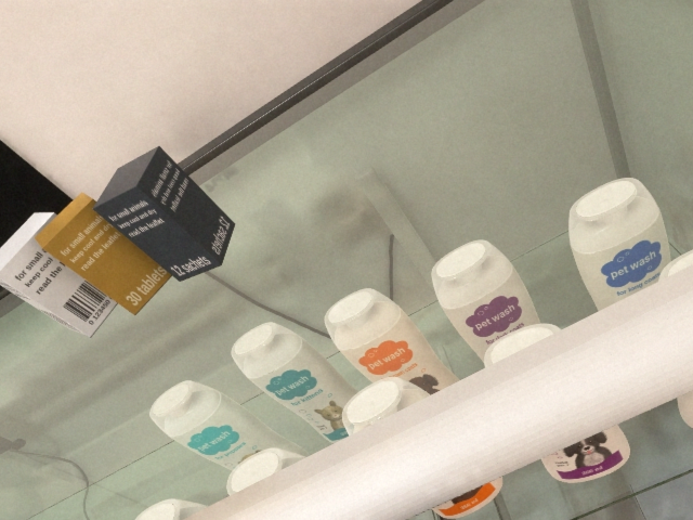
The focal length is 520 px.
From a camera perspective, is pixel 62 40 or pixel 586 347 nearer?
pixel 586 347

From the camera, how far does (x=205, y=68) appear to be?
671mm

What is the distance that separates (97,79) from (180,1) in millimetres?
145

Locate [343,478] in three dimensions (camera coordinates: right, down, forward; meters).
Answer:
(-0.001, 0.116, 0.277)

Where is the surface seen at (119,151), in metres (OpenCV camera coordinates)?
(-0.309, -0.149, 0.722)

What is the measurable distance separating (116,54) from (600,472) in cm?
69.5

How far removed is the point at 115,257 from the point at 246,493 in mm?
300

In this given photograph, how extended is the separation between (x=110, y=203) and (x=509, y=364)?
365 mm

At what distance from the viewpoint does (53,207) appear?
0.743 meters

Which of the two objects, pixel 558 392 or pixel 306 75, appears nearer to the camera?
pixel 558 392

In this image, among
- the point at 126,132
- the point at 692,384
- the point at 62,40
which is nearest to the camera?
the point at 692,384

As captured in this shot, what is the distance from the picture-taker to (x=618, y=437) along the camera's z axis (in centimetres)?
42.9

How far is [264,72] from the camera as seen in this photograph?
0.685m

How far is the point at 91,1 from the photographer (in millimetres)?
607

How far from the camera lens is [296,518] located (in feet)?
0.918

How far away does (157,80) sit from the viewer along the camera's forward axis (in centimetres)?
67.2

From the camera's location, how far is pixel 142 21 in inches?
24.69
